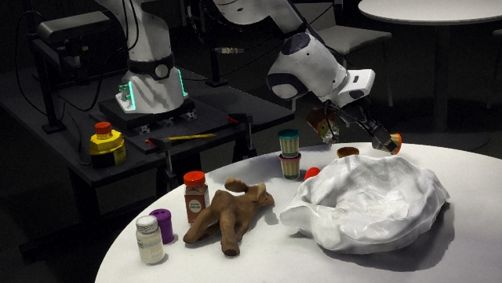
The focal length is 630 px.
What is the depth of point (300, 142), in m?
3.458
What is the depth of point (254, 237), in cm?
125.0
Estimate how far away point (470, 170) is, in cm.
143.8
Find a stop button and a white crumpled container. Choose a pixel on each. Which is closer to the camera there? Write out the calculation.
Stop button: pixel (103, 156), depth: about 149.3 cm
White crumpled container: pixel (331, 204), depth: about 130.7 cm
Comparison: 130.7 < 149.3
Answer: white crumpled container
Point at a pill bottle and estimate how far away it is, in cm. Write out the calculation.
Location: (151, 248)
Edges: (138, 247), (162, 243)
Size in pixels = sqrt((162 - 138)^2 + (247 - 243)^2) = 24 px
Actual size: about 4.6 cm
Depth = focal length * actual size / size in pixels = 630 * 4.6 / 24 = 120.8 cm
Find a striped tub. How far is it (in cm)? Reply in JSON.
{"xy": [376, 144], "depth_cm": 148.9}
